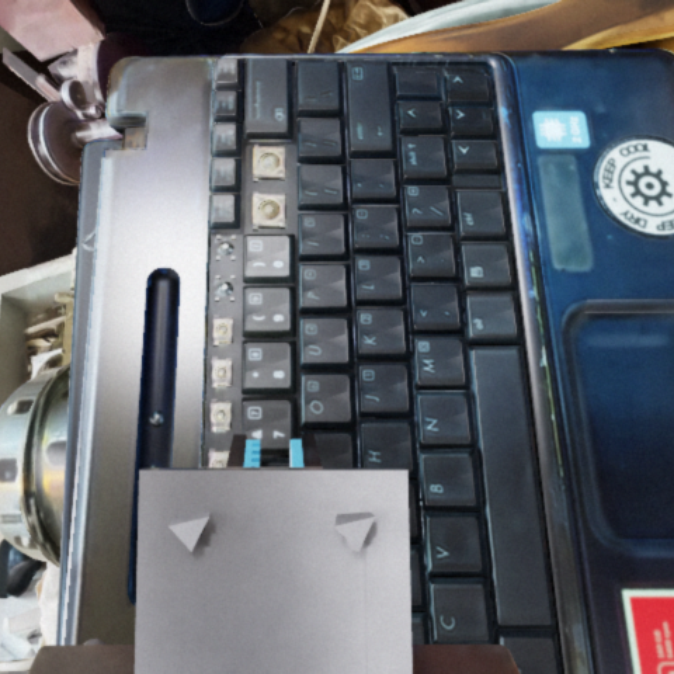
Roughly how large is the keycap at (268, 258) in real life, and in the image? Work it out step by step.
Physical size ≈ 1.8 cm
Endpoints: (242, 258), (294, 258)
Size in pixels = 294 - 242 = 52 px
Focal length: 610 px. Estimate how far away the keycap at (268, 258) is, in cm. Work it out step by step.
Depth = focal length · physical size / size in pixels = 610 · 1.8 / 52 = 21.1 cm
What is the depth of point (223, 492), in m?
0.061
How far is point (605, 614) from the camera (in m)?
0.178
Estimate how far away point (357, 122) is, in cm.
22.2
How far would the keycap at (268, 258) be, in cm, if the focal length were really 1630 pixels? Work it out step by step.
Depth = focal length · physical size / size in pixels = 1630 · 1.8 / 52 = 56.4 cm
